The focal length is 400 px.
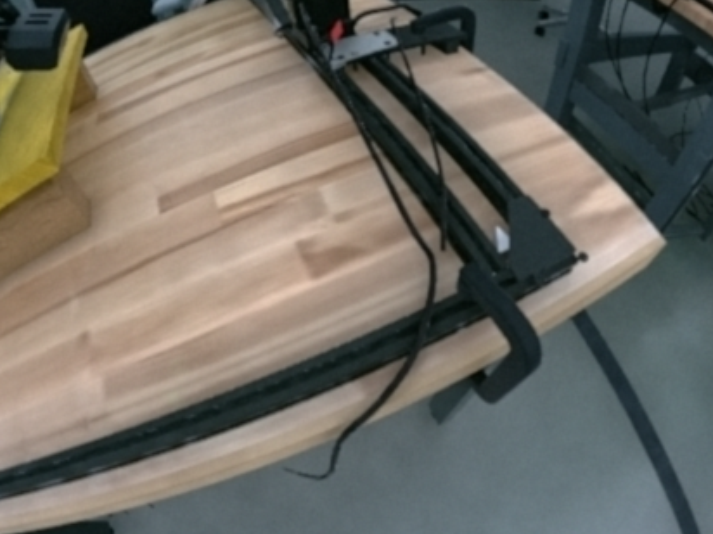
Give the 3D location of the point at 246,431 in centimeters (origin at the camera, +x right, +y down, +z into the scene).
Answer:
(-6.8, 10.3, 23.1)

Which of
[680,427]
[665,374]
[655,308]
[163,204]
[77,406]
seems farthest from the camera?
[655,308]

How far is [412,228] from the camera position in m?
0.250

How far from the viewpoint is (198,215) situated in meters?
0.328

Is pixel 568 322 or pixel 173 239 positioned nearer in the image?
pixel 173 239

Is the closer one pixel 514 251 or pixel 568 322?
pixel 514 251

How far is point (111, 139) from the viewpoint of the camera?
409 millimetres

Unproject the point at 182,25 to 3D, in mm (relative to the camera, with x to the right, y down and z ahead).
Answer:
(-304, -437, 581)

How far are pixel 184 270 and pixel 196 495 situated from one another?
3.191ft

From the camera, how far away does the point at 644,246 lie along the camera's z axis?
0.283m

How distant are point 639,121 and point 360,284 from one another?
4.534ft

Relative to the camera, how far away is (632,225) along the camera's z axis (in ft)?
0.967

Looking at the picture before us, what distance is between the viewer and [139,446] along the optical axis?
0.678 feet

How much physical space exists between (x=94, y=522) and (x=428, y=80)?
4.343ft

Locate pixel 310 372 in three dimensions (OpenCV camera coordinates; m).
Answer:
(-0.027, 0.064, 0.235)

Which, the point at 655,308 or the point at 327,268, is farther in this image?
the point at 655,308

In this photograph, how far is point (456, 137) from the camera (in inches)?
12.92

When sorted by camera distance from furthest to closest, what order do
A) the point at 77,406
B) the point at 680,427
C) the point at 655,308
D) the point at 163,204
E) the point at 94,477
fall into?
the point at 655,308, the point at 680,427, the point at 163,204, the point at 77,406, the point at 94,477

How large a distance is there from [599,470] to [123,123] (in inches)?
53.12

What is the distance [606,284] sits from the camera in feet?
0.884

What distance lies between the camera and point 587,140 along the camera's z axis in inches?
56.73

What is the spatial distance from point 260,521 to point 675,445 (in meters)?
1.284

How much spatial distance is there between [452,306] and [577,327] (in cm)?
112.0
